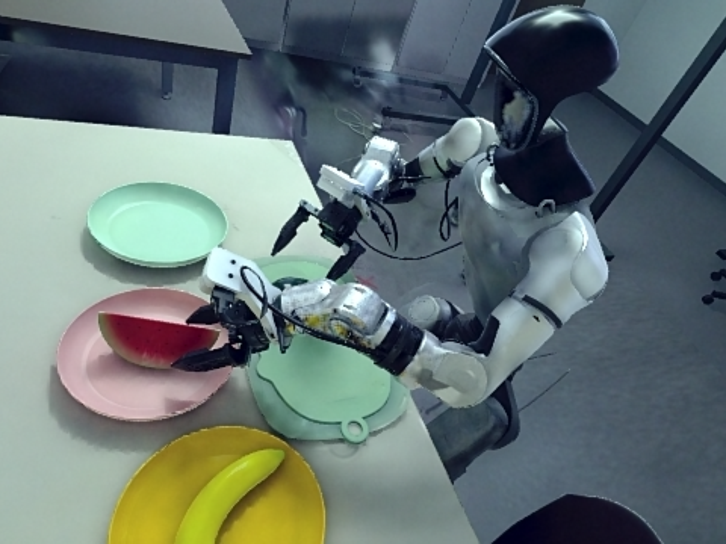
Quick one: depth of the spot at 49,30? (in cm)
123.1 cm.
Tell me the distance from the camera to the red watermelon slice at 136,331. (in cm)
57.2 cm.
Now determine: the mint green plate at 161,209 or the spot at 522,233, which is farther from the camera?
The mint green plate at 161,209.
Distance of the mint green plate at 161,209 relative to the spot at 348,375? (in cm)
41.5 cm.
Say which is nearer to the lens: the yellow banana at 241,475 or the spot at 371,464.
The yellow banana at 241,475.
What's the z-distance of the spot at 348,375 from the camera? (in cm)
66.3 cm.
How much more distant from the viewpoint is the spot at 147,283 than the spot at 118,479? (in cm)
19.0 cm.
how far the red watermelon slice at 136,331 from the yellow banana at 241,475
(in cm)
20.7 cm.
